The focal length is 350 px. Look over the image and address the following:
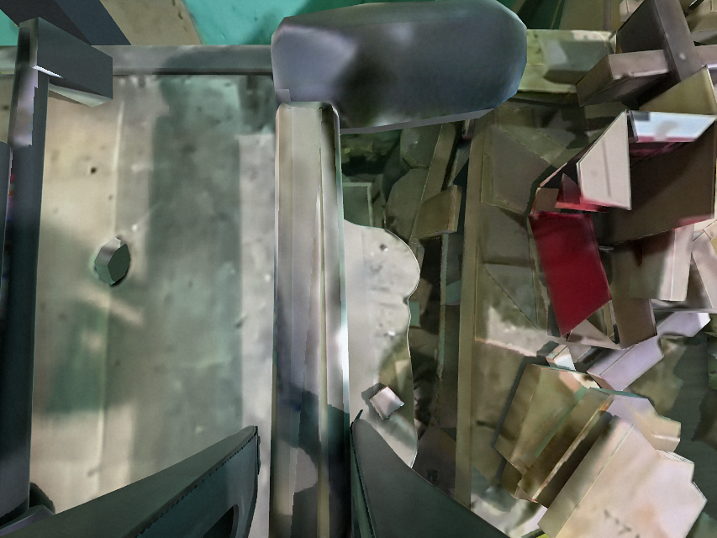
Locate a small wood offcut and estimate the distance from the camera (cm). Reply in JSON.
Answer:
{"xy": [382, 402], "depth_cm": 26.1}

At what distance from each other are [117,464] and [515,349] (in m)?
0.251

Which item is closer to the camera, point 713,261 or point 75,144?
point 75,144

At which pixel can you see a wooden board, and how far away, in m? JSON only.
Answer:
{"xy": [595, 414], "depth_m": 0.199}

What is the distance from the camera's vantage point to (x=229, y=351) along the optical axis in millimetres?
134

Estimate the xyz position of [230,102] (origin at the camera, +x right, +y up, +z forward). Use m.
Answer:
(-0.058, 0.076, 0.155)

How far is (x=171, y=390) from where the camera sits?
0.130 m

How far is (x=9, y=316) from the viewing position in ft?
0.369

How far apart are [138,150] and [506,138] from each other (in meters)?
0.263

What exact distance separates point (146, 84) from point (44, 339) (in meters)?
0.116

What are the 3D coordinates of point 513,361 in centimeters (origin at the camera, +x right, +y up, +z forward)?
(11.7, -7.0, 26.5)

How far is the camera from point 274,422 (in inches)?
3.16

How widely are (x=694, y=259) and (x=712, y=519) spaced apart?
19.7cm

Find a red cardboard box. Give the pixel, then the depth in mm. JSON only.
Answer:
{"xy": [643, 184], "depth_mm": 234}

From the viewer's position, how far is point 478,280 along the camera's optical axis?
271 millimetres

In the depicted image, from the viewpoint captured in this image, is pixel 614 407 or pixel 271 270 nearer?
pixel 271 270

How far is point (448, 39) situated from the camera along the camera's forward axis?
97mm

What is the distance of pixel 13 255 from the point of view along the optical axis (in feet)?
0.376

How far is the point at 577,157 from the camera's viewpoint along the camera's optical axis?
23.8 centimetres

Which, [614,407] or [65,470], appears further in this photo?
[614,407]
